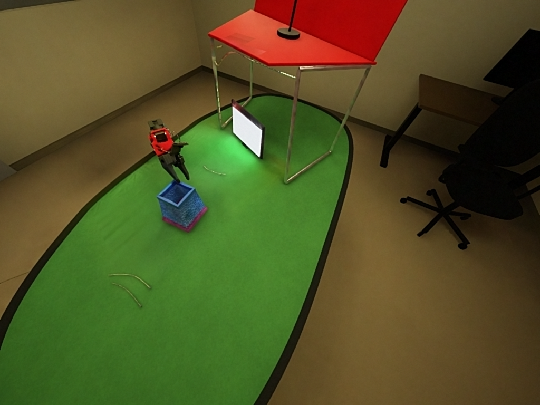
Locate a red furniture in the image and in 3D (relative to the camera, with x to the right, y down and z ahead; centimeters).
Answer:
(347,33), at (31.1, -68.0, 76.5)

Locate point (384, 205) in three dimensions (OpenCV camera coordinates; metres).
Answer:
(1.133, 0.034, 1.887)

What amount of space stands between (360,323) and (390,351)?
0.216 metres

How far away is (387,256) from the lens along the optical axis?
1586 millimetres

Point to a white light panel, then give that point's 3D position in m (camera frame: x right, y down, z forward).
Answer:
(251, 133), at (-0.091, -0.348, 0.955)

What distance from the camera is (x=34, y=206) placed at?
152.2cm

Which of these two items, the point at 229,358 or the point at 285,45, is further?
the point at 285,45

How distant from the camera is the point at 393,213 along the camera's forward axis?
6.059ft

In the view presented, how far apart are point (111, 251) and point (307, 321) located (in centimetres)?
117.5

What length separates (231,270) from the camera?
2.243 ft

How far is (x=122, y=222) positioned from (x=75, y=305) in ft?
0.950

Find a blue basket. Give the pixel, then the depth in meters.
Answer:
(185,206), 0.673 meters

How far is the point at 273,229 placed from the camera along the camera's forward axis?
79.3 cm

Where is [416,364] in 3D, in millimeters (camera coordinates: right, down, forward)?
(915, 1014, 1189)

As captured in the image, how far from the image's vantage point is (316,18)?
818 mm

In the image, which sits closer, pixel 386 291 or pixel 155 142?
pixel 155 142

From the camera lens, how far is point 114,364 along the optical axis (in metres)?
0.516

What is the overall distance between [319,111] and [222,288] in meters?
1.293

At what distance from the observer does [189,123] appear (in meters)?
2.318
